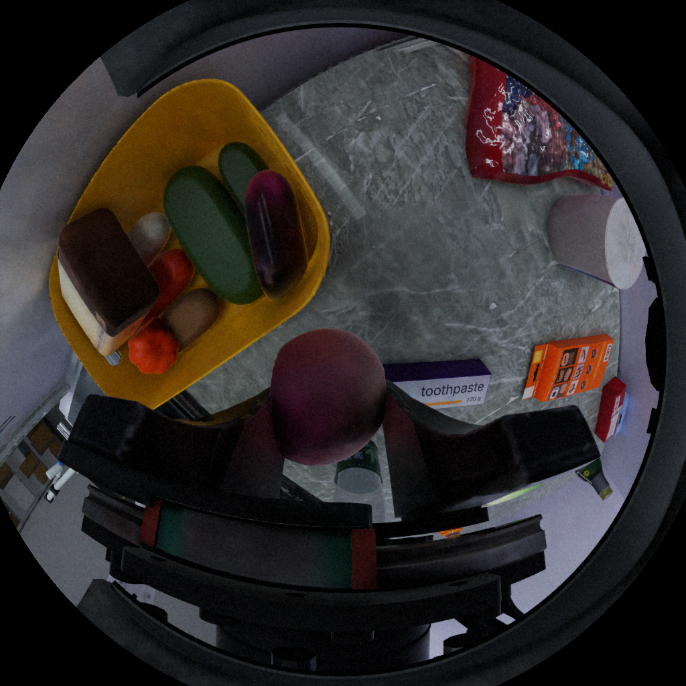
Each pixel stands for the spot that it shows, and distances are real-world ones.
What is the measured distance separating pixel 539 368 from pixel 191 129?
0.527 m

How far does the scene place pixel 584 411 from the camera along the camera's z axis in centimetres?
38.2

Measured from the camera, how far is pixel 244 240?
221mm

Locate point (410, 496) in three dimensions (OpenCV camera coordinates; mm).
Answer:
(24, 55, 79)

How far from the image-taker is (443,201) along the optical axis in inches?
9.27

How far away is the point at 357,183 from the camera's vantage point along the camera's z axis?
231mm

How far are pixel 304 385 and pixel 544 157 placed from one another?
0.320 m

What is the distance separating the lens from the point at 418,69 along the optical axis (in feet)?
0.529

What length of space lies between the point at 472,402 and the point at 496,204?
247 mm

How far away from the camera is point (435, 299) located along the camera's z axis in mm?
286

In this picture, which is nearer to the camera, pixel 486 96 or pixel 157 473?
pixel 157 473

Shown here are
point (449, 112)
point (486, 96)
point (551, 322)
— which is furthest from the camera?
point (551, 322)

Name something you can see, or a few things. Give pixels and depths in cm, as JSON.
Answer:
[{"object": "potato", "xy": [193, 324], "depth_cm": 25.6}, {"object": "dark eggplant", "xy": [277, 228], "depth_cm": 17.0}, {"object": "orange box", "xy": [577, 366], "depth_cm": 29.8}]

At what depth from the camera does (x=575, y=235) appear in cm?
18.9

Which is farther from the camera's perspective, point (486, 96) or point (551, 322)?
point (551, 322)

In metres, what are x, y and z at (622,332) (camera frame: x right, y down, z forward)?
(0.562, -0.021, 0.302)

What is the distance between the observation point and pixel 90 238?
0.137 metres

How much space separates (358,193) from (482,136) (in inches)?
6.06
